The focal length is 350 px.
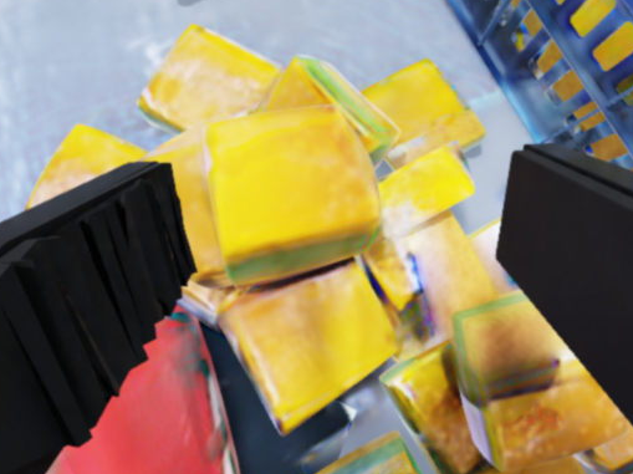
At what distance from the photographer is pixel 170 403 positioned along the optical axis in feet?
0.616

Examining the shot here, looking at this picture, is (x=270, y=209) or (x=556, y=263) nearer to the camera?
(x=556, y=263)

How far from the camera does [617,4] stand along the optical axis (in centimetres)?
16.6

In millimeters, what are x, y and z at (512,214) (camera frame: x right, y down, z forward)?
(43, -5, 74)

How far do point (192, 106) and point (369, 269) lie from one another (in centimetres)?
16.1

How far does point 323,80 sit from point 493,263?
0.152m

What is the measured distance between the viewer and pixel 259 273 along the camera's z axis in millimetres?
158

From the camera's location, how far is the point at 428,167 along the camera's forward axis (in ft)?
0.628

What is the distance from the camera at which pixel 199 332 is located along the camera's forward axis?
245 millimetres

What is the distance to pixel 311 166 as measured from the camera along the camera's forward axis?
15.7 cm

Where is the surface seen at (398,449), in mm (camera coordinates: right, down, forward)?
(47, 120, 203)

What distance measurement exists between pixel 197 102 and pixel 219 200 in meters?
0.124

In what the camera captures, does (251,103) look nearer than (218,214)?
No

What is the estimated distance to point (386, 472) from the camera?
19.4 centimetres

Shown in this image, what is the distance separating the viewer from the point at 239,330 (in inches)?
7.02

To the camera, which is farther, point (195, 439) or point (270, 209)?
point (195, 439)

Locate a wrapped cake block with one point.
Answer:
[292, 169]

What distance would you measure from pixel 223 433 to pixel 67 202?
21.5cm
